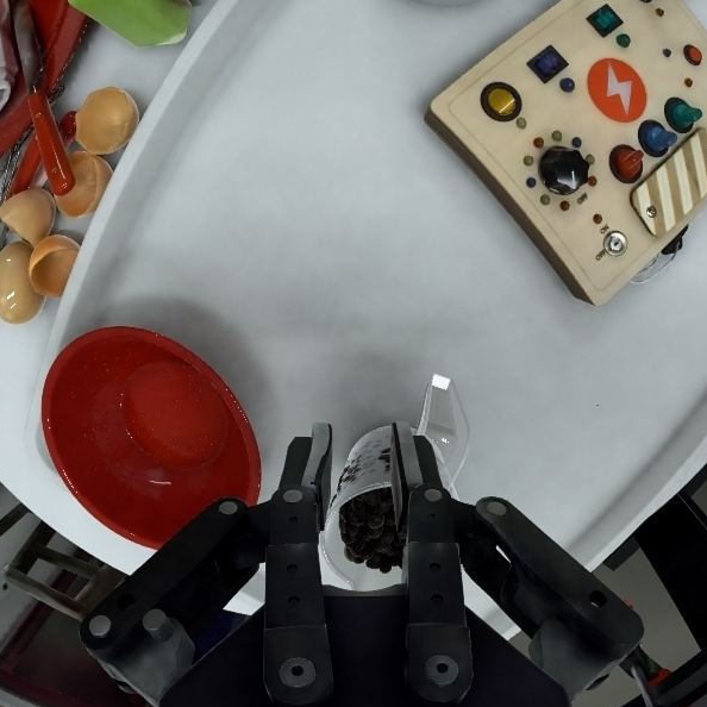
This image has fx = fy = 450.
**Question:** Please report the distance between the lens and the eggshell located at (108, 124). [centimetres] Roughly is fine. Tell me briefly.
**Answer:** Its depth is about 25 cm.

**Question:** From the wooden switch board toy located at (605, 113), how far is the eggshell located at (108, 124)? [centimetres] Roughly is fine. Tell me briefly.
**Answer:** Just about 31 cm.

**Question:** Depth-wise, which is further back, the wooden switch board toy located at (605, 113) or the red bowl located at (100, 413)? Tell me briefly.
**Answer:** I think the red bowl.

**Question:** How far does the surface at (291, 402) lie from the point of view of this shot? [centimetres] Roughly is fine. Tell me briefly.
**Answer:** Close to 30 cm.

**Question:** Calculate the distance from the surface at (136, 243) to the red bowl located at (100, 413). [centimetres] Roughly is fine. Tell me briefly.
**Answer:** That's roughly 13 cm.

